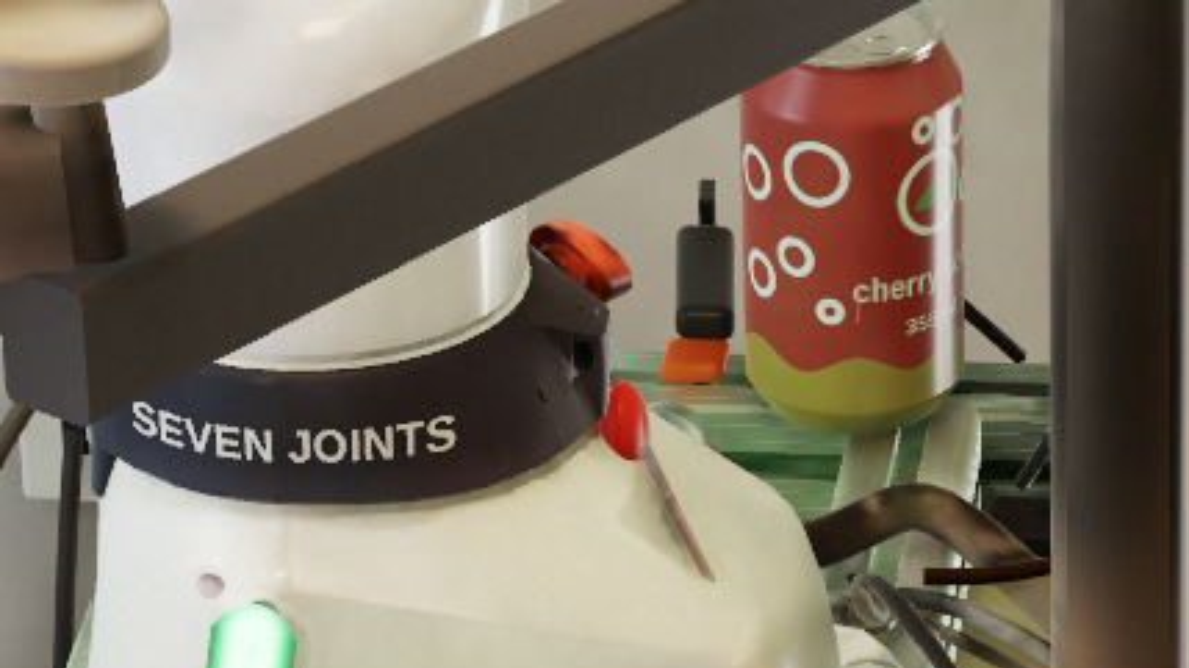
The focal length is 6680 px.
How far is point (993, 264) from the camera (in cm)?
255.7
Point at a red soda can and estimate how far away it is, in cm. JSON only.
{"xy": [824, 300], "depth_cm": 191.6}
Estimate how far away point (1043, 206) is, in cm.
254.3
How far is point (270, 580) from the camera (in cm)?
167.3
